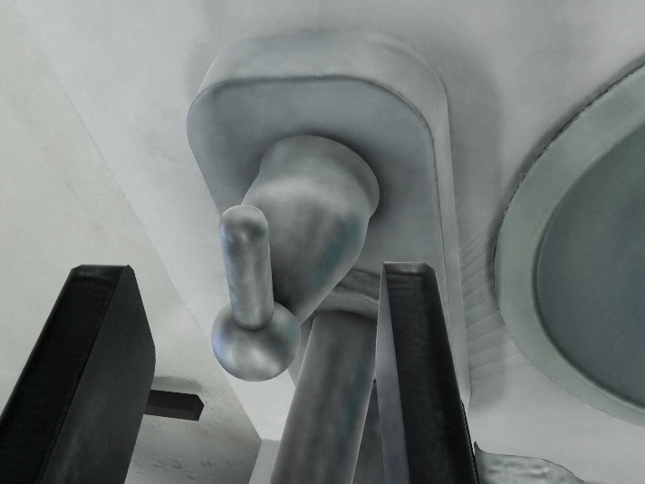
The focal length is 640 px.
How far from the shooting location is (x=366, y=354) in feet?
0.545

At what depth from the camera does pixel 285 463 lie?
146 mm

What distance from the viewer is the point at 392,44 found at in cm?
13.3

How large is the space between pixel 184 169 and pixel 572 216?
0.118 metres

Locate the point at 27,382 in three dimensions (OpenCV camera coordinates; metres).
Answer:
(-0.031, 0.015, 0.067)

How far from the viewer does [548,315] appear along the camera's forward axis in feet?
0.620

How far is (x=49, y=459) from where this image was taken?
0.200 feet

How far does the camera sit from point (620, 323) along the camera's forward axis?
21.4 centimetres

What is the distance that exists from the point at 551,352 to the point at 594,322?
26 millimetres

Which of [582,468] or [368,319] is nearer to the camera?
[368,319]

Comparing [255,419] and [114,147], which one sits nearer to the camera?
[114,147]

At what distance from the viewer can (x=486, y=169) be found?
0.503 ft

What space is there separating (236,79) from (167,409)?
1.201 metres

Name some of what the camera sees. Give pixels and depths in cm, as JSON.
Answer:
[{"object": "faucet handle", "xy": [302, 198], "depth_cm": 12.6}, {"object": "tap spout", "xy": [320, 469], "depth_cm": 14.3}]

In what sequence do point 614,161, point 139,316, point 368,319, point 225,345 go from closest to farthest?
point 139,316
point 225,345
point 368,319
point 614,161

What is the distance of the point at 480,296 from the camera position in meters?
0.188

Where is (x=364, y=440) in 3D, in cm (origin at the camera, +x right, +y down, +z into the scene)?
(1.3, 6.0, 19.5)
